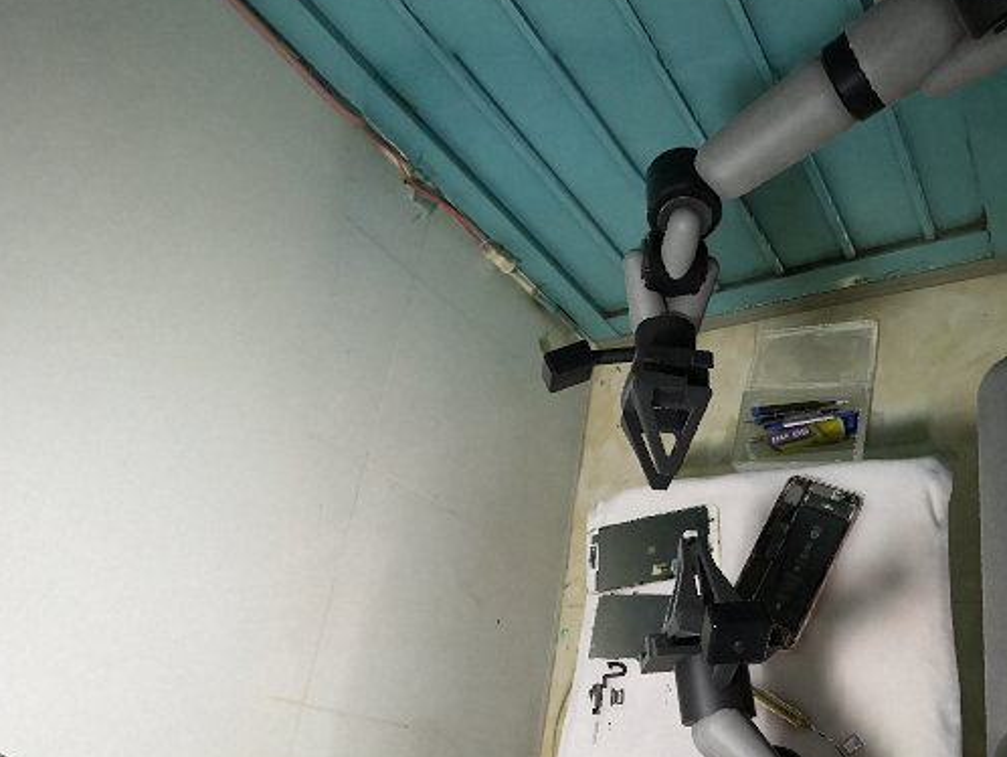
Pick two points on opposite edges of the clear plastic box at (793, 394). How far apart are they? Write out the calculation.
True span: about 16.1 cm
Endpoints: (752, 390), (869, 402)
Span in pixels = sqrt((869 - 752)^2 + (402 - 390)^2) = 118 px
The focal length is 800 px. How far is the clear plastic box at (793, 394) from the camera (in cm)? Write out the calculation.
Depth = focal length * true span / span in pixels = 800 * 16.1 / 118 = 109.2 cm
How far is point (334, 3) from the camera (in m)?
0.831
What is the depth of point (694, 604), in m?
0.612
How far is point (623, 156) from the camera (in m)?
0.966
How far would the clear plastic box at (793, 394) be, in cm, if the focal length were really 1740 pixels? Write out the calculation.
Depth = focal length * true span / span in pixels = 1740 * 16.1 / 118 = 237.4 cm
